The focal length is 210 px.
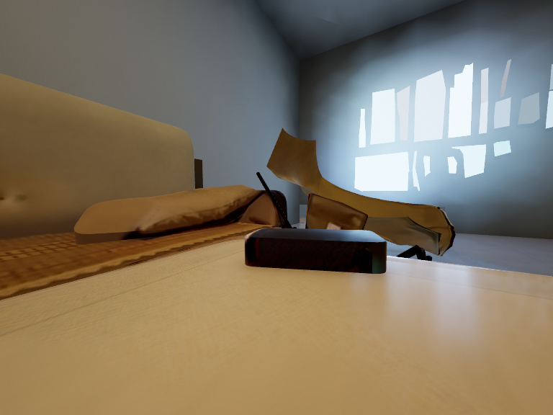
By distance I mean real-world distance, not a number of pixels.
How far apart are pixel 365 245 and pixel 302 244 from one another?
0.044 meters

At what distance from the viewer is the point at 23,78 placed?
39.77 inches

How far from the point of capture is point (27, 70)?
101.9 cm

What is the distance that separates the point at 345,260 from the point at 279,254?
0.158 ft

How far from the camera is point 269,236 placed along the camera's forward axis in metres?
0.163

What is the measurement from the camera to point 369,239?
153mm

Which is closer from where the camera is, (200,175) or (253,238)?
(253,238)

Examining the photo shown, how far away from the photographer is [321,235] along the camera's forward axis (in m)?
0.164

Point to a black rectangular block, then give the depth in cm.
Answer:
(348, 243), 14.8 cm

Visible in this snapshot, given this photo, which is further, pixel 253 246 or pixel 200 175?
pixel 200 175

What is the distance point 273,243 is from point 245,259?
0.027 meters

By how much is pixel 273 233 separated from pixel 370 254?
2.92 inches

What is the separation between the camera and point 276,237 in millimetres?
161

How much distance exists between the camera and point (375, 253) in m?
0.145

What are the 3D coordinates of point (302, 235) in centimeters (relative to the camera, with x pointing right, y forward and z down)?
(2.1, 16.6, 2.2)

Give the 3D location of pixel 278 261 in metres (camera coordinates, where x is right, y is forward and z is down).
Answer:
(0.001, 0.158, 0.041)

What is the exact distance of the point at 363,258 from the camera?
14.7 cm
